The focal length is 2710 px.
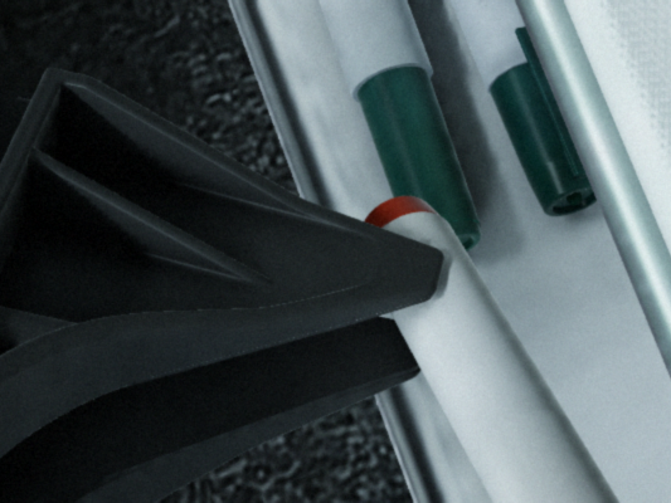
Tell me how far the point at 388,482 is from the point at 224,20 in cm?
25.9

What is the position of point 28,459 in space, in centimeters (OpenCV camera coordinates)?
(-5.4, 3.7, 48.1)

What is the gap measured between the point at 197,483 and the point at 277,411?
0.823 metres

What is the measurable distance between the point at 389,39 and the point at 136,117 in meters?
0.131

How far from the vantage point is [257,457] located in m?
1.308

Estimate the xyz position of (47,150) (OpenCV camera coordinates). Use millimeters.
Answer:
(-52, -18, 493)

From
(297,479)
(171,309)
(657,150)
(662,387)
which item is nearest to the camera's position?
(657,150)

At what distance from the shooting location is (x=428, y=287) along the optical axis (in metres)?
0.495

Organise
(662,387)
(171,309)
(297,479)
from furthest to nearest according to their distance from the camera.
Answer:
(297,479) → (662,387) → (171,309)

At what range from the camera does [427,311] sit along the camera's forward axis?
49.7 cm

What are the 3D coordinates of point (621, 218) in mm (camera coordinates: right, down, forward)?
(38, -4, 364)

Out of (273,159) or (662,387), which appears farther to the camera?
(273,159)

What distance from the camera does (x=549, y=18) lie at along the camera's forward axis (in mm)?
374

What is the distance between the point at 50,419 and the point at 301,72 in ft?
0.649

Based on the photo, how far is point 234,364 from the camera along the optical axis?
1.652 feet

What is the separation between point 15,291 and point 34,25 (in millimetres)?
944

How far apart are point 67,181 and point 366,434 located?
0.831 meters

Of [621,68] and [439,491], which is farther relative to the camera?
[439,491]

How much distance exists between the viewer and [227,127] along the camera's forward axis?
1364mm

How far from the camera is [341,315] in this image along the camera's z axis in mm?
485

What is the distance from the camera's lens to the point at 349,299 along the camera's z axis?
1.594ft

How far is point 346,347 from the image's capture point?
509 millimetres
